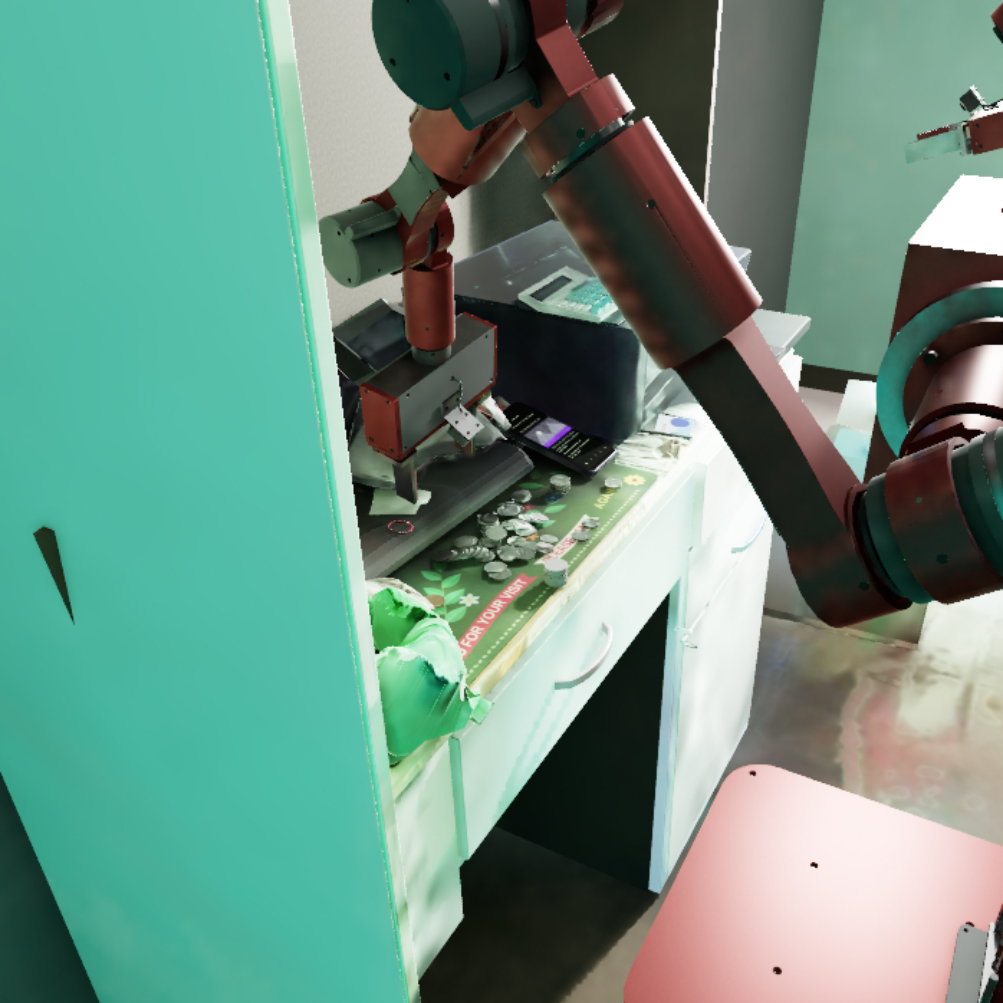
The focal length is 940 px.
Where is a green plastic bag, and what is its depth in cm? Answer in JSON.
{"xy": [423, 684], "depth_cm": 74.1}
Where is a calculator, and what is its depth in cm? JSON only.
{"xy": [571, 302], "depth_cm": 125.4}
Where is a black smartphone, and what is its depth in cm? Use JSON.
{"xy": [585, 460], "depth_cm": 122.5}
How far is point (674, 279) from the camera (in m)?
0.520
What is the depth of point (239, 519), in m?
0.667
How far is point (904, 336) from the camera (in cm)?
72.8
